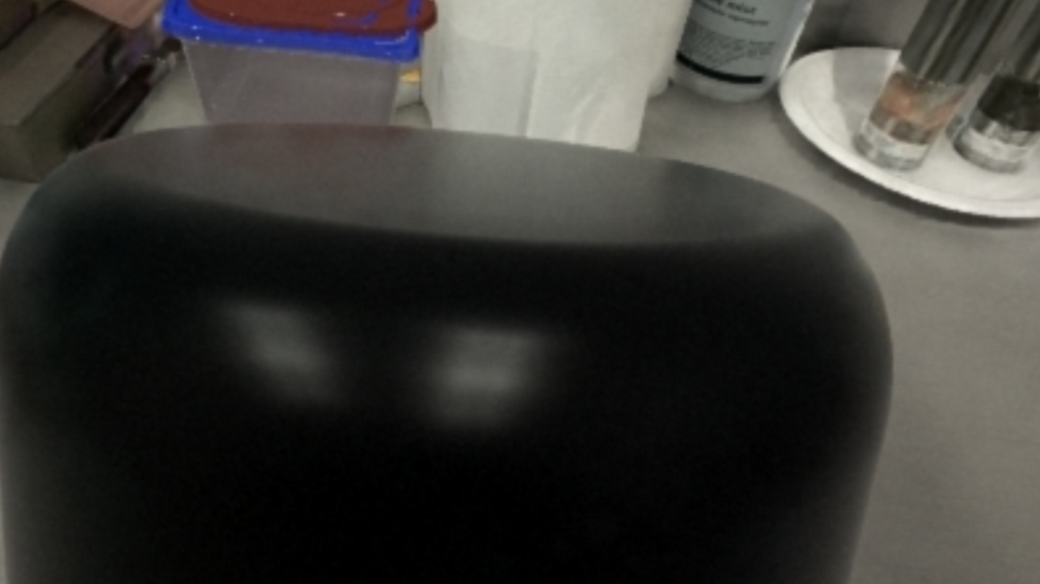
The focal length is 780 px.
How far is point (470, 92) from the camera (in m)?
0.490
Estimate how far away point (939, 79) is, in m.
0.527
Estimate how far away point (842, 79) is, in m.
0.660
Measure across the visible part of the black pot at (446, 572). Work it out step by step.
True span: about 17.5 cm
Edge pixels: (0, 513), (867, 513)
Span in the image = 867 - 0 = 867 px
